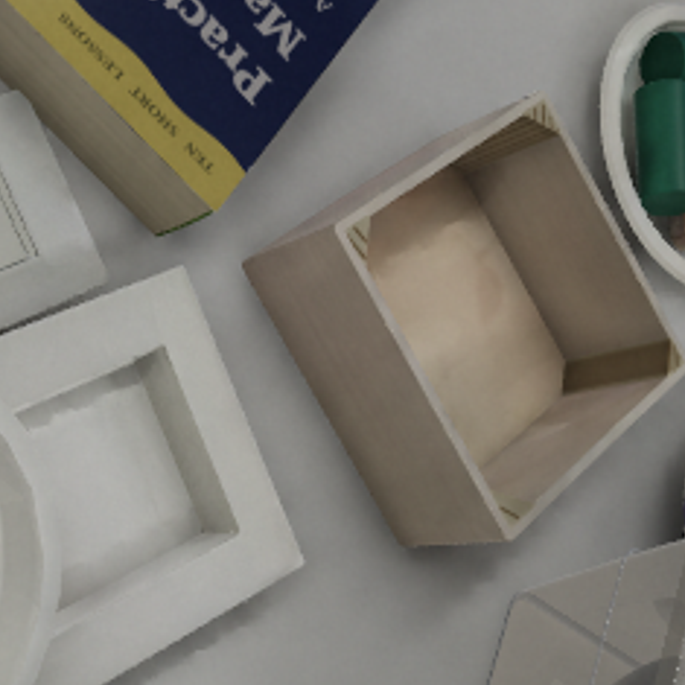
range to the wooden box located at 488,249: 22.1 in.
the wooden box located at 488,249 est. width: 5.7 in.
the green cylinder located at 680,182 depth: 23.5 in.
